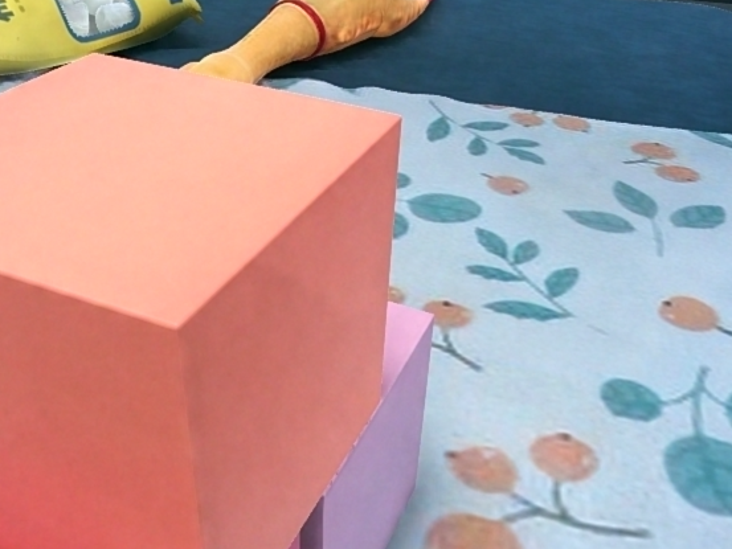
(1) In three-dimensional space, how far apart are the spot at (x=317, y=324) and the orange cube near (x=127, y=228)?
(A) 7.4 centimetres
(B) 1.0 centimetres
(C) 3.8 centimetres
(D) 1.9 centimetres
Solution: C
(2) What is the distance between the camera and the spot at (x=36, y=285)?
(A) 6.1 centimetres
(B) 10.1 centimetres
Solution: B
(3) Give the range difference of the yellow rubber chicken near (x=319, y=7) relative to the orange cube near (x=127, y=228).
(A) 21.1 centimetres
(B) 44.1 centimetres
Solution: B
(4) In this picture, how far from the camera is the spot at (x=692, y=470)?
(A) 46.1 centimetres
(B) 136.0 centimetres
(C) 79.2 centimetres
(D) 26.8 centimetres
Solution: D
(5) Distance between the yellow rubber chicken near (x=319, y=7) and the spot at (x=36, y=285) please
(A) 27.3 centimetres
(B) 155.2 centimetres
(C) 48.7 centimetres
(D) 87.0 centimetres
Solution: C
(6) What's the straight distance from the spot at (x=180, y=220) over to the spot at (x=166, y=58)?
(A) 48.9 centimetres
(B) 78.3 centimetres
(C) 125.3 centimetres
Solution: A
